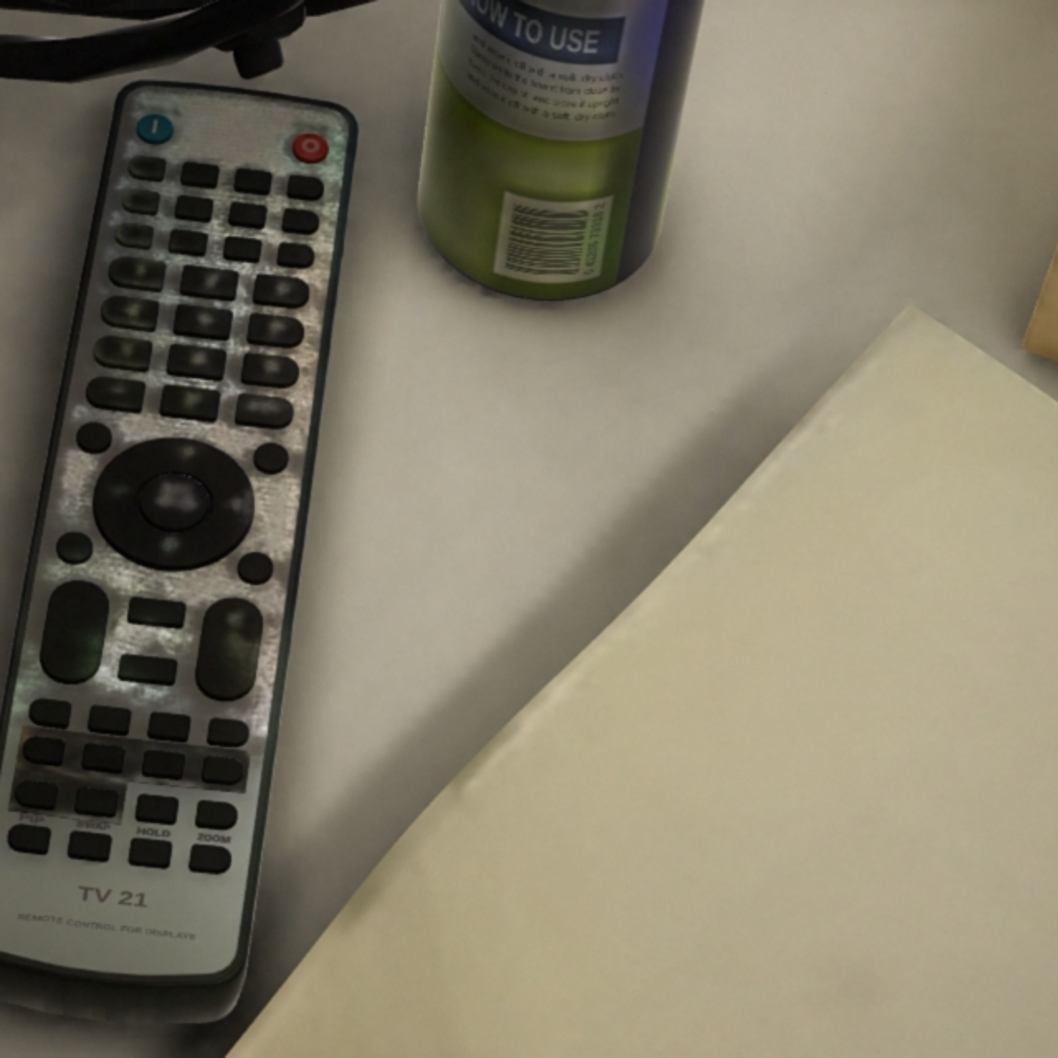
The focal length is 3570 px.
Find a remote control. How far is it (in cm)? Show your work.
Pixel: (192, 392)
Opposite edges: (31, 534), (300, 572)
Span in pixels = √((300 - 31)² + (572 - 534)²) = 272 px
Physical span ≈ 5.0 cm
Distance from the camera = focal length × physical span / span in pixels = 3570 × 5.0 / 272 = 65.6 cm
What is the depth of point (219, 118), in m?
0.72
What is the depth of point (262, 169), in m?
0.71
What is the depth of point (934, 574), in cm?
64.7
